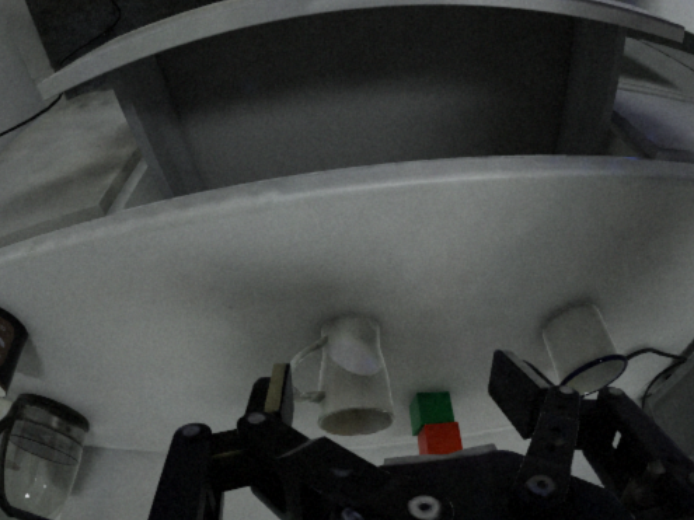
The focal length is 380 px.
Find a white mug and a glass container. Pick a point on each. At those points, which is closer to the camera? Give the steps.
White mug: pixel (362, 393), depth ≈ 31.5 cm
Glass container: pixel (46, 456), depth ≈ 52.5 cm
Comparison: 31.5 < 52.5
Closer: white mug
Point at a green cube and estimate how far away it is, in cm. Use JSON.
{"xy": [431, 405], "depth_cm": 50.2}
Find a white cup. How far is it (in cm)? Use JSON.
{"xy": [589, 338], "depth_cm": 33.1}
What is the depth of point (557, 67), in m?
0.332
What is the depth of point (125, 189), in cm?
39.1
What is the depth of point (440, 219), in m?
0.284
